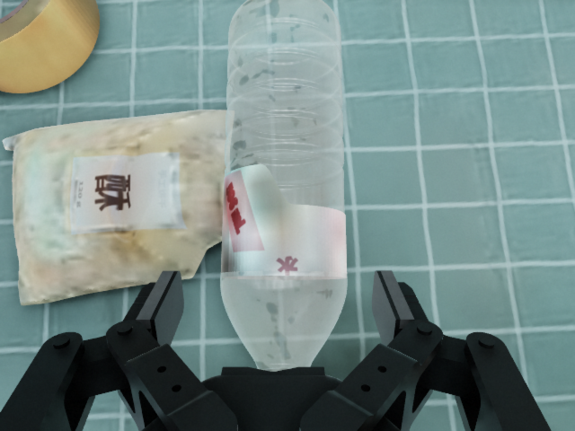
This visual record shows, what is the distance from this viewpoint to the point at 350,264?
24.9 cm

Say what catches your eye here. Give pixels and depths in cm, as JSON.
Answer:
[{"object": "clear plastic bottle", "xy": [285, 215], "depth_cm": 18.7}]

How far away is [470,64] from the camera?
272mm

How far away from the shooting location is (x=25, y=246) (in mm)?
232

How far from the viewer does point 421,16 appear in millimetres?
279

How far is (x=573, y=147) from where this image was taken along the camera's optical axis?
26.1 cm

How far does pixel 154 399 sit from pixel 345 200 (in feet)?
0.58

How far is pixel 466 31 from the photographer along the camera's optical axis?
0.908 ft

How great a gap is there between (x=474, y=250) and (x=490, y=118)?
0.09m

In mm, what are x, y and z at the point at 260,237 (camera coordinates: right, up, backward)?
(-13, -10, -187)

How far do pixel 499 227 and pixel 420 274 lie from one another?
0.06 m

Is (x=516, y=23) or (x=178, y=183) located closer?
(x=178, y=183)

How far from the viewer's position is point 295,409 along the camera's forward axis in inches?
4.30

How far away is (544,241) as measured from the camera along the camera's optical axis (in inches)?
9.86

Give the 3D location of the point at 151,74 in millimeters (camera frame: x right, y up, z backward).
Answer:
(-91, 94, -273)

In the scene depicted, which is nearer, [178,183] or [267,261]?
[267,261]

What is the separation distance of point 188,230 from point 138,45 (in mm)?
141
